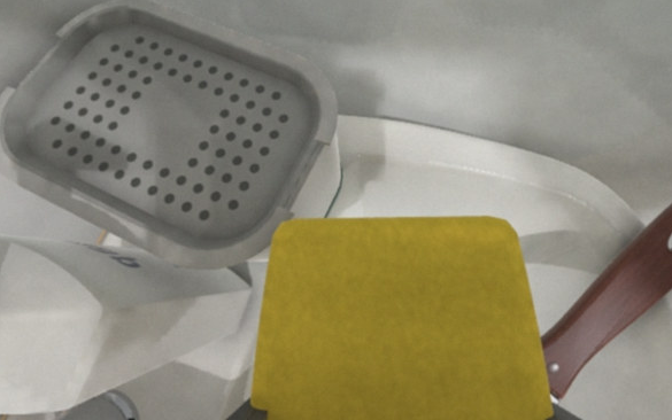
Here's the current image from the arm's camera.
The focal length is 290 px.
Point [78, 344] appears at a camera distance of 9 cm.
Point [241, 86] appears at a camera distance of 13 cm.
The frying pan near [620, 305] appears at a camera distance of 17 cm.
